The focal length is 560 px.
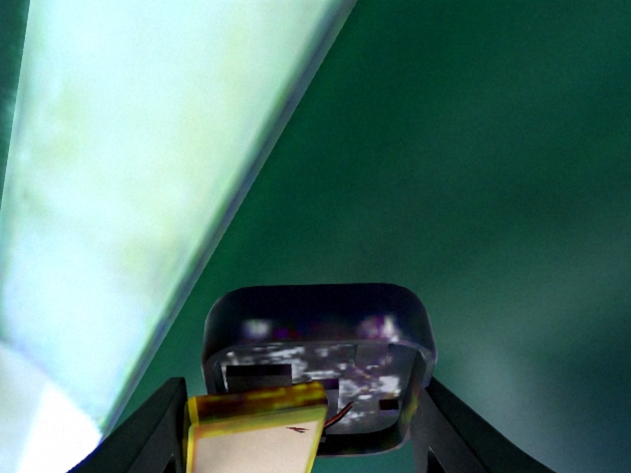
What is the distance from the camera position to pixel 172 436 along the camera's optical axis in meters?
0.098

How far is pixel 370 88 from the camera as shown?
10.4 centimetres

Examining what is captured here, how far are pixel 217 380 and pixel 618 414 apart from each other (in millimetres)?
179

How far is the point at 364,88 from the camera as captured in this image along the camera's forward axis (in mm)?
104

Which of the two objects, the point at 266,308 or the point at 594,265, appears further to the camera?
the point at 594,265

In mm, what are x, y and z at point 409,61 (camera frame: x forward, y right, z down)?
(100, 17, -31)

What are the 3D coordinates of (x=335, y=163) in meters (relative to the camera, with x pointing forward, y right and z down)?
(0.117, 0.004, -0.015)

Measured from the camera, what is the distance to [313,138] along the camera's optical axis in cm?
11.2

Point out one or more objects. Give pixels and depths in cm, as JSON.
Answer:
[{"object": "black circuit board case", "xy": [302, 365], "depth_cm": 10.4}]

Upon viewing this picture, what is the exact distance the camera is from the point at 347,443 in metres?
0.127

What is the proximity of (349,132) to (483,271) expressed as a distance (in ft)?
0.192

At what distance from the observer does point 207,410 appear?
0.098 m

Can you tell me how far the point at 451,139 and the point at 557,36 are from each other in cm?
2.6

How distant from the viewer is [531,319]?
16.3cm

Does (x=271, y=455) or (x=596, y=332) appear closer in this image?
(x=271, y=455)

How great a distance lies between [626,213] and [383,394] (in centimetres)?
7.2

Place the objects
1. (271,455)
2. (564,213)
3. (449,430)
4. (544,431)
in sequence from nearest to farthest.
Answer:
(449,430)
(271,455)
(564,213)
(544,431)

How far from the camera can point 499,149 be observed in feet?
0.380
